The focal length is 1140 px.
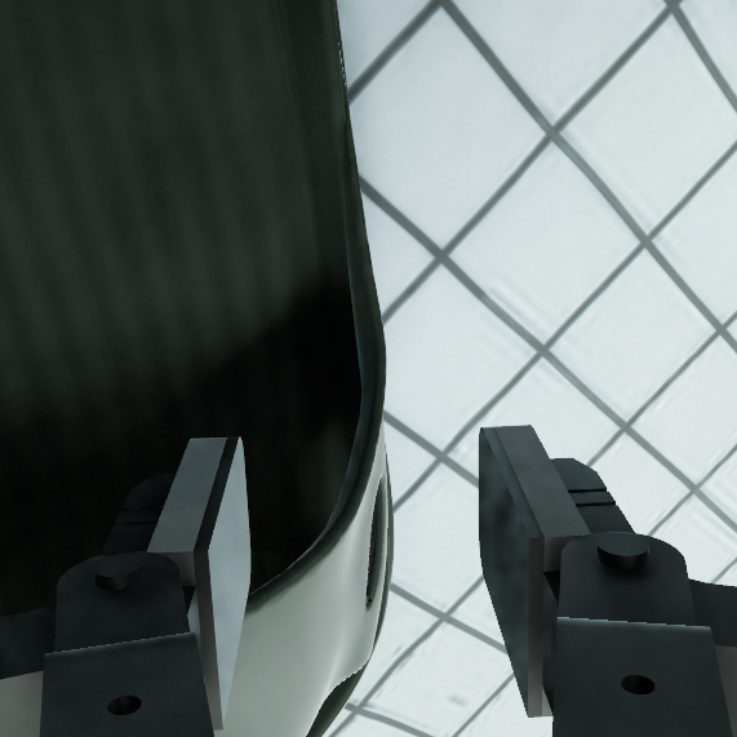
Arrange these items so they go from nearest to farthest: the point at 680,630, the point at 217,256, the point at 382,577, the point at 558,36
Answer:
the point at 680,630
the point at 217,256
the point at 558,36
the point at 382,577

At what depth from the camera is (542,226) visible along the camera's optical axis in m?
0.274

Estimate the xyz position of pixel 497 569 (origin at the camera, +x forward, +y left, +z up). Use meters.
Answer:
(0.145, -0.016, -0.026)

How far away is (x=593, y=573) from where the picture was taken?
0.111 m

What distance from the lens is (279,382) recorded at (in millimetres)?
250

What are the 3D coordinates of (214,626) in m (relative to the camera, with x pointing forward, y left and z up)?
(0.123, 0.017, -0.028)

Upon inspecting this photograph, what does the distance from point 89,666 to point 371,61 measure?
0.167 metres

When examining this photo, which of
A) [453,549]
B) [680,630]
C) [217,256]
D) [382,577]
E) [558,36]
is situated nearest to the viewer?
[680,630]

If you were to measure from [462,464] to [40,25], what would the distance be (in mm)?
166

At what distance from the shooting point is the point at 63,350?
8.67 inches

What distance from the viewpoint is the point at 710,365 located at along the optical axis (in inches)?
13.03

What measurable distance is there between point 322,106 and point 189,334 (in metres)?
0.055

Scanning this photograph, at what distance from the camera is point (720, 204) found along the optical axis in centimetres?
29.8

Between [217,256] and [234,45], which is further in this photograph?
[217,256]

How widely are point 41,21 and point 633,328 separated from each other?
18.2 centimetres

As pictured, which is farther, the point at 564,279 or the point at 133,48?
the point at 564,279

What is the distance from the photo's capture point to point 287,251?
9.11 inches

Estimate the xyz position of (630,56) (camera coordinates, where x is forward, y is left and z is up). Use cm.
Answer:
(25.9, -5.9, 7.1)

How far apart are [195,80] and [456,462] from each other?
13.8cm

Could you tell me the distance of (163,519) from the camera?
0.128 m

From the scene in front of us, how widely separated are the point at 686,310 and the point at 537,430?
2.06 inches

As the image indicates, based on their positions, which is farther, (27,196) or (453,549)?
(453,549)

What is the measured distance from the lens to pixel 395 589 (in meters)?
0.320
